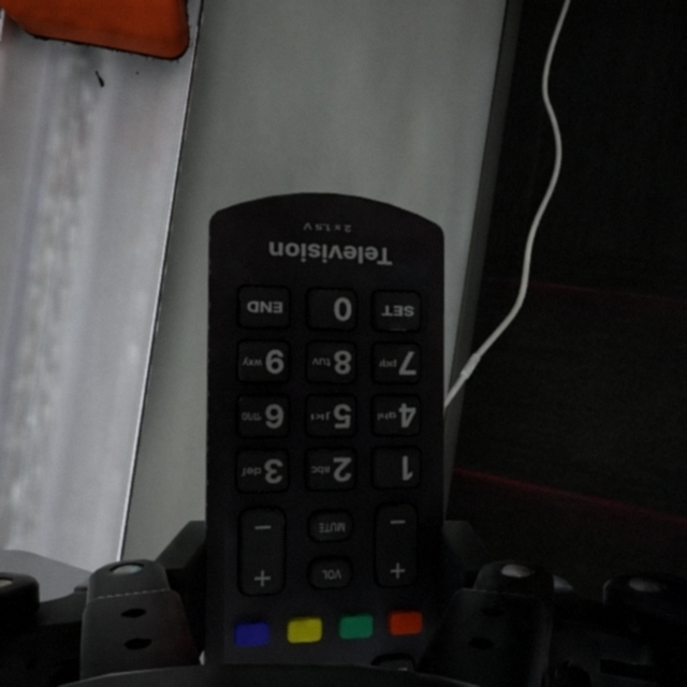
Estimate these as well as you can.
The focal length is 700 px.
how much farther is the spot at pixel column 82, row 529 compared to the spot at pixel column 352, row 280
98 mm
How far is the spot at pixel column 102, row 453 from where the picture was taken?
242 mm
Is the spot at pixel column 39, row 11 less than 110 mm out from the lens?
nope
From this vantage point, how far off is the spot at pixel column 620, row 118?
1050 mm
The spot at pixel column 443, row 160 and the spot at pixel column 539, row 9: which is further from the camera?
the spot at pixel column 539, row 9
How far is the spot at pixel column 620, row 118 to the spot at pixel column 102, row 453?
1023 mm
Distance, the spot at pixel column 352, row 280 to the spot at pixel column 82, row 529?
156 mm
